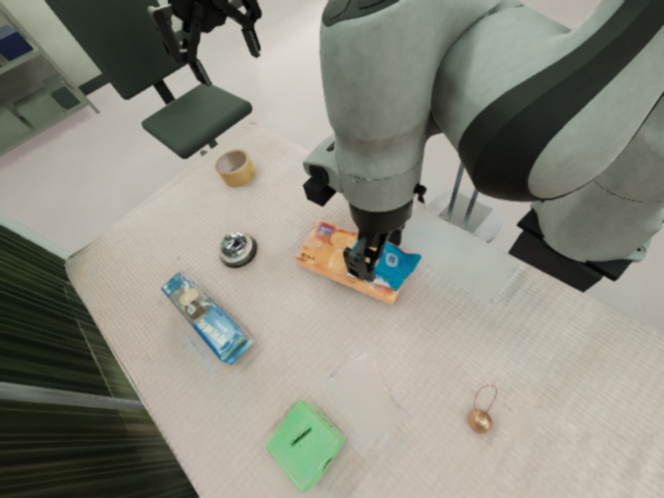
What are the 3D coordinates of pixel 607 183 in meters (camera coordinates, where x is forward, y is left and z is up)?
(0.409, -0.382, 0.091)

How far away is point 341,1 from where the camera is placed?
186 millimetres

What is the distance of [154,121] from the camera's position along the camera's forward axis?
4.908 feet

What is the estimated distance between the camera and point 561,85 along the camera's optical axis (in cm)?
15.1

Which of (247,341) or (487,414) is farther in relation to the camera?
(247,341)

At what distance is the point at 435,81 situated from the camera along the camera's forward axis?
0.230 m

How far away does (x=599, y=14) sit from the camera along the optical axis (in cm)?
14.3

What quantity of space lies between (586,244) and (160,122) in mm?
1739

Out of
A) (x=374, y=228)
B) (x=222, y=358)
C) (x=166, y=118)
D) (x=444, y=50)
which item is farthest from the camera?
(x=166, y=118)

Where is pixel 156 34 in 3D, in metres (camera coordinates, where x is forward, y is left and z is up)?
(1.406, 0.839, 1.022)

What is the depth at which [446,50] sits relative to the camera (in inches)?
8.49

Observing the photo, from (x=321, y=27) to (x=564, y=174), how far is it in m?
0.185

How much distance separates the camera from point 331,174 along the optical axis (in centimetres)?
31.2

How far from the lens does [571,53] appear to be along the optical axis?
0.495 feet

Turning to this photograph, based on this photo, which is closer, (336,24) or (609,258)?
(336,24)

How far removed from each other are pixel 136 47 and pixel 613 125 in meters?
1.841

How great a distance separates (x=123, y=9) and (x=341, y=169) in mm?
1662
